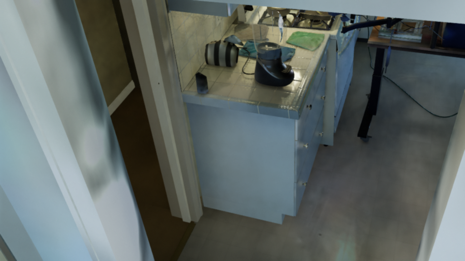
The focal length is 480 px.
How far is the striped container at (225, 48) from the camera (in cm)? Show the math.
True size ≈ 18.1 cm
Opposite edges: (205, 48), (238, 51)
Size in pixels = √((238 − 205)² + (51 − 48)²) = 33 px
Depth = focal length × true size / size in pixels = 480 × 18.1 / 33 = 263.3 cm
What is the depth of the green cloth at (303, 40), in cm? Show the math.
True size ≈ 19.7 cm
Opposite edges: (288, 39), (321, 42)
Size in pixels = √((321 − 288)² + (42 − 39)²) = 33 px
Depth = focal length × true size / size in pixels = 480 × 19.7 / 33 = 286.5 cm
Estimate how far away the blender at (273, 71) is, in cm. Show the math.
True size ≈ 20.4 cm
Opposite edges: (254, 70), (294, 73)
Size in pixels = √((294 − 254)² + (73 − 70)²) = 40 px
Depth = focal length × true size / size in pixels = 480 × 20.4 / 40 = 244.8 cm
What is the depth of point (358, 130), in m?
3.372
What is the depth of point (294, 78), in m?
2.492
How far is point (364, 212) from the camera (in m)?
2.933
